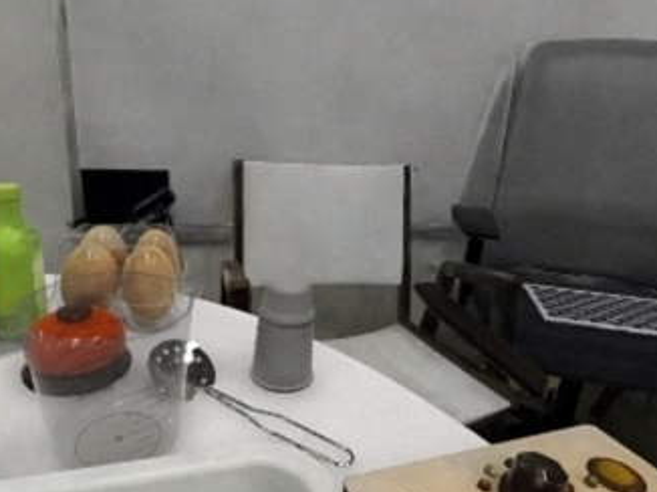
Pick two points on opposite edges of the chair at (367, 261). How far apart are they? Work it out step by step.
Physical size ≈ 66.3 cm
Edge pixels: (234, 192), (513, 337)
Size in pixels = √((513 − 234)² + (337 − 192)²) = 314 px
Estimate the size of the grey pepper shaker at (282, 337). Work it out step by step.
Physical size ≈ 7.7 cm
Edge pixels: (282, 276), (282, 393)
Size in pixels = 393 − 276 = 117 px
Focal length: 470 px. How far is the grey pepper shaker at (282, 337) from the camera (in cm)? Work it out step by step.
Distance = focal length × physical size / size in pixels = 470 × 7.7 / 117 = 30.9 cm
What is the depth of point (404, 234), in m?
1.189
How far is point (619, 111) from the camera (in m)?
1.170
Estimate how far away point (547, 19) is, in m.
1.214
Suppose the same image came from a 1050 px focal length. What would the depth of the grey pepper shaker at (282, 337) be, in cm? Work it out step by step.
Distance = focal length × physical size / size in pixels = 1050 × 7.7 / 117 = 69.1 cm
